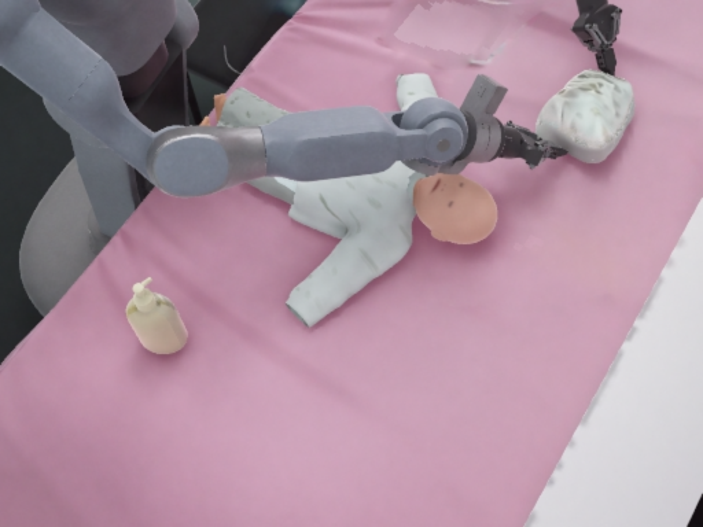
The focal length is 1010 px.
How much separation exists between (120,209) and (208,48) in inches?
19.45

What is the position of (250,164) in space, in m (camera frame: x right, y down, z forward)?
(-0.134, -0.132, 1.338)

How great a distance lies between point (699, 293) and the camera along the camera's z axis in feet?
3.201

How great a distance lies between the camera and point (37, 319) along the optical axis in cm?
239.2

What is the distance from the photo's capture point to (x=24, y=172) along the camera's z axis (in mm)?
2598

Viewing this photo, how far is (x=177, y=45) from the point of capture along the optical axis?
1678mm

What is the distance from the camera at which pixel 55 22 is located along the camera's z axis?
126.1 centimetres

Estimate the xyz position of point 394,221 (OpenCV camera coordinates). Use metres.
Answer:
(0.066, -0.064, 1.533)

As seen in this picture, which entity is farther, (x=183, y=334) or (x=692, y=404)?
(x=183, y=334)

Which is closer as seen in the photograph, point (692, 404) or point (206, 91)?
point (692, 404)

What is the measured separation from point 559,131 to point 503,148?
0.172m

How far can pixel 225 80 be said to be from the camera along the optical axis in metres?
2.187

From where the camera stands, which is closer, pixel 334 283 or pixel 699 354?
pixel 699 354

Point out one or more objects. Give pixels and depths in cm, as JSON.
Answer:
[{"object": "cream pump bottle", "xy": [162, 320], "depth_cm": 142.4}, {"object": "baby doll", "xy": [462, 213], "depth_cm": 149.9}]

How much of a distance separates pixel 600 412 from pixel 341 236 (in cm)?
72.3

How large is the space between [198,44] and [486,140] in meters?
0.995

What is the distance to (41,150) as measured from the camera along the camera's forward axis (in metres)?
2.628

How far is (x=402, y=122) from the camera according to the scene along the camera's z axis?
141.8cm
